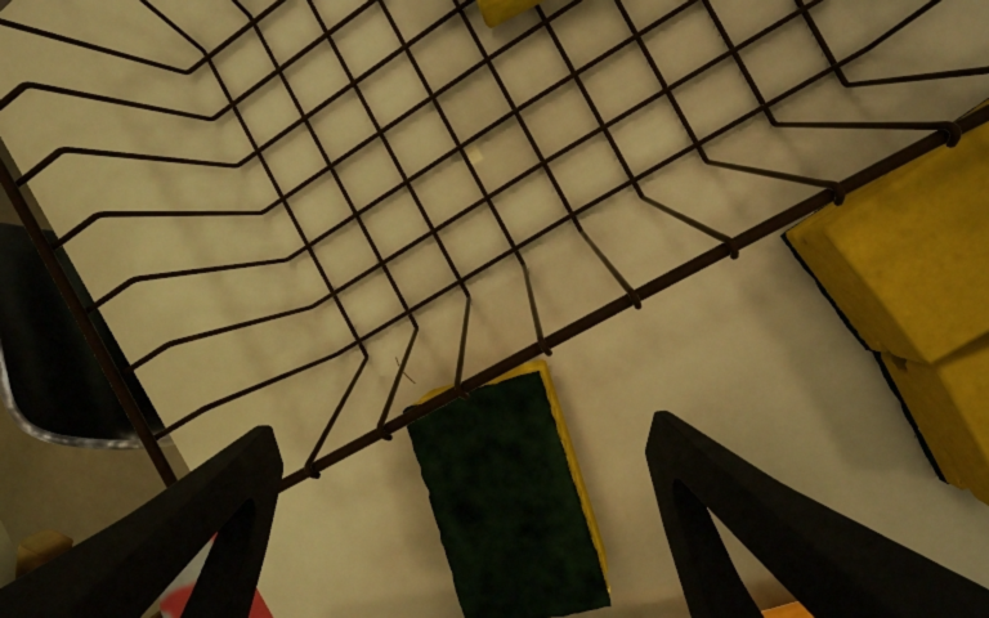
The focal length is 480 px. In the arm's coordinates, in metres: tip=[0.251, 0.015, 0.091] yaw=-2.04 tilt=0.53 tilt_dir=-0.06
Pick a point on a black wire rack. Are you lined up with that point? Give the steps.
Black wire rack: pixel (850, 184)
Where the gripper would land: (525, 351)
Gap right in the image ≈ 0.102 m
Gap up in the image ≈ 0.062 m
Image right, in the arm's axes = (cos(yaw), sin(yaw)) = (cos(-2.04), sin(-2.04)) = (-0.452, -0.892)
Image up, in the arm's axes = (-sin(yaw), cos(yaw)) = (0.892, -0.452)
Move = gap right * image right + gap up * image up = 0.102 * (-0.452, -0.892) + 0.062 * (0.892, -0.452) = (0.009, -0.119) m
New position = tip + move = (0.251, 0.015) + (0.009, -0.119) = (0.260, -0.104) m
Length of the move = sqrt(0.009^2 + (-0.119)^2) = 0.119 m
Lined up (within 0.02 m)? 0.119 >= 0.02, so no
